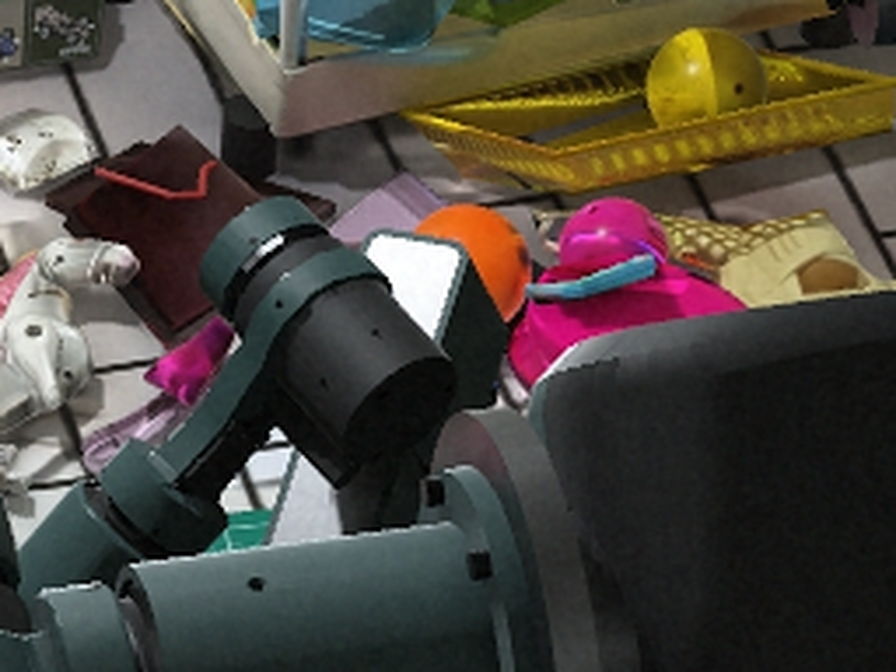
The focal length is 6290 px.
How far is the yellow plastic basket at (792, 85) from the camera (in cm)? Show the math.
Physical span ≈ 6.8 cm
Edges: (637, 49), (663, 178)
Span in pixels = √((663 − 637)² + (178 − 49)²) = 132 px
Distance = focal length × physical span ÷ span in pixels = 6290 × 6.8 ÷ 132 = 324.0 cm
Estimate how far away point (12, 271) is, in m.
3.039
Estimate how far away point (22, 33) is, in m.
3.176
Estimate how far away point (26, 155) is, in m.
3.094
